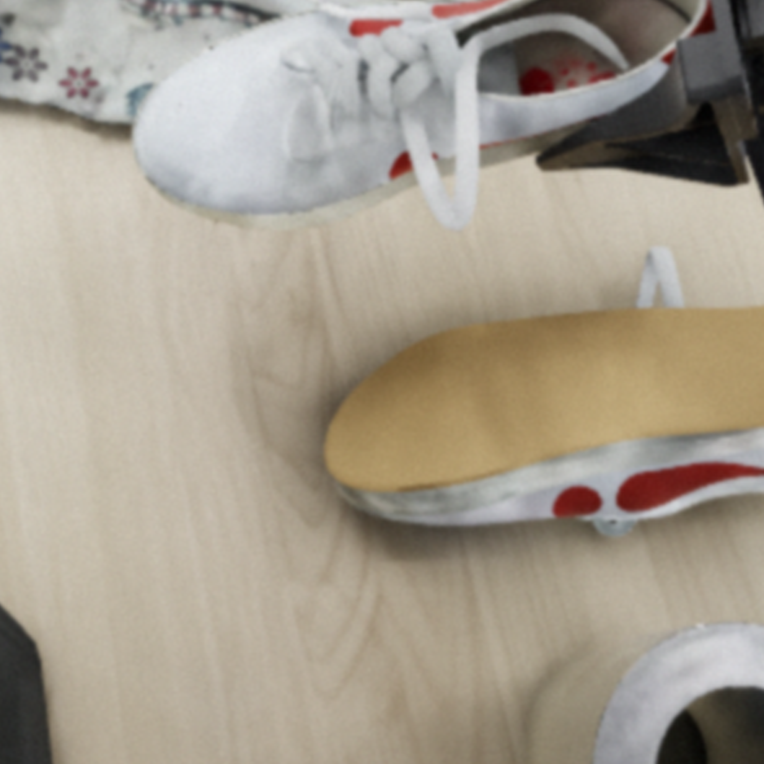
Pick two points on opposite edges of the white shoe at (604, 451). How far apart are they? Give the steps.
Physical size ≈ 10.4 cm
Edge pixels: (571, 313), (625, 533)
Size in the image = √((625 - 571)² + (533 - 313)²) = 227 px
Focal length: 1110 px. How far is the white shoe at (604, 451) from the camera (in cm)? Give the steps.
Depth = focal length × physical size / size in the image = 1110 × 10.4 / 227 = 50.9 cm
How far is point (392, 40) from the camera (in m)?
0.411
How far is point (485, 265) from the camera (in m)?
0.570
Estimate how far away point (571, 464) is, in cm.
47.5
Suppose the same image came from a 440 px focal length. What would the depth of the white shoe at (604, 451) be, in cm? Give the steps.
Depth = focal length × physical size / size in the image = 440 × 10.4 / 227 = 20.2 cm
